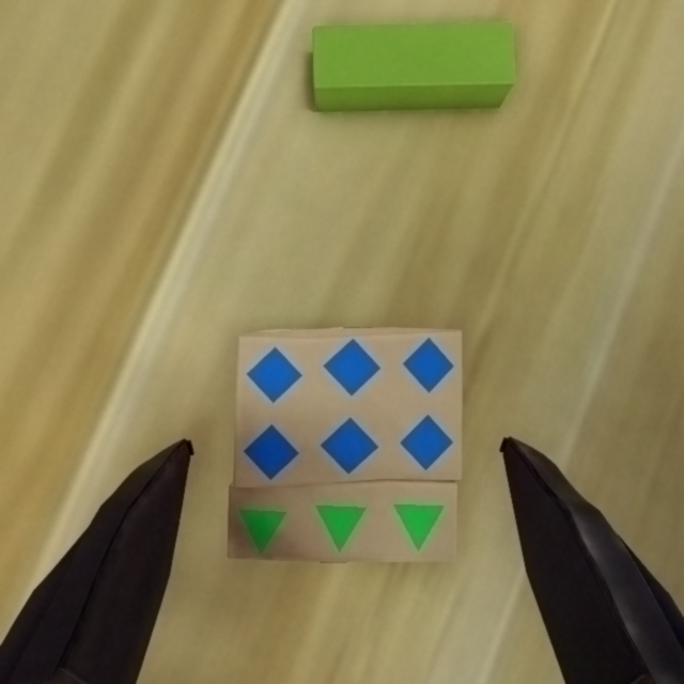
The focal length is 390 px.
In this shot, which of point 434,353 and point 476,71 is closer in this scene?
point 434,353

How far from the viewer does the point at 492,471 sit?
0.485ft

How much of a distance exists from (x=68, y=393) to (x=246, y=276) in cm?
8.0

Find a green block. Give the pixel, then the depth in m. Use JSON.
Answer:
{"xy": [366, 77], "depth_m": 0.141}

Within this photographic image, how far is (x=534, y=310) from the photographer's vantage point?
0.496 ft

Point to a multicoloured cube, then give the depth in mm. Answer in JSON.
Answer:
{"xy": [371, 447], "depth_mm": 92}

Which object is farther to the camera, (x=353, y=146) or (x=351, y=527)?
(x=353, y=146)

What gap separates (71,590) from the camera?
61 millimetres

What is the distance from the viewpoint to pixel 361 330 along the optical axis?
0.095 metres

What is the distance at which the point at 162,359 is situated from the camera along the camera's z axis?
15.0cm

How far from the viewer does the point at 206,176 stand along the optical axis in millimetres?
154

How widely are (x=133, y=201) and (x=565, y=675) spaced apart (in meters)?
0.189

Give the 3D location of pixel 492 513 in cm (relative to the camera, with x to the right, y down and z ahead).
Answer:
(5.6, 6.4, 14.7)

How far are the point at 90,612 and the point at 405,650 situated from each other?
127 millimetres

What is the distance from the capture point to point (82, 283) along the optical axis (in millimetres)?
151

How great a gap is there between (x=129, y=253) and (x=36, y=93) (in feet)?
0.246

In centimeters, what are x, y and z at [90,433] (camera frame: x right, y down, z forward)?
(-9.5, 3.4, 14.8)

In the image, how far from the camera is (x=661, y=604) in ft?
0.220

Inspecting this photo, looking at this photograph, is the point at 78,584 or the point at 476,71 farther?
the point at 476,71
